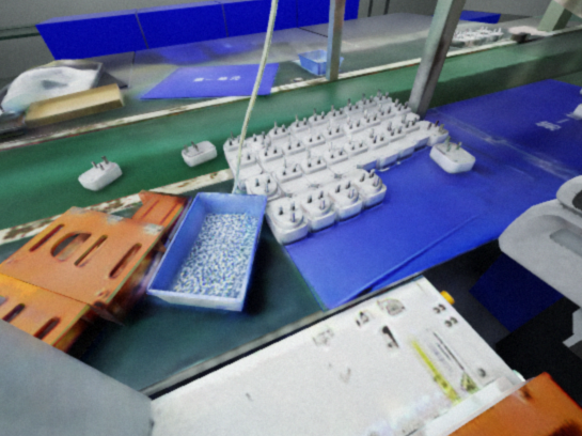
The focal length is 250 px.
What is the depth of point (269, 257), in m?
0.42
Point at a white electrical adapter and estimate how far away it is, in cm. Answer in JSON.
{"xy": [421, 135], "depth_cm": 59.8}
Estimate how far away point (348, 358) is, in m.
0.33
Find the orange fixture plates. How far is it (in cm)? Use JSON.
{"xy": [91, 273], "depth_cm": 34.0}
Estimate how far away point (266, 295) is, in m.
0.37
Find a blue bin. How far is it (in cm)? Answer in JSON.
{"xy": [210, 201], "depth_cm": 47.0}
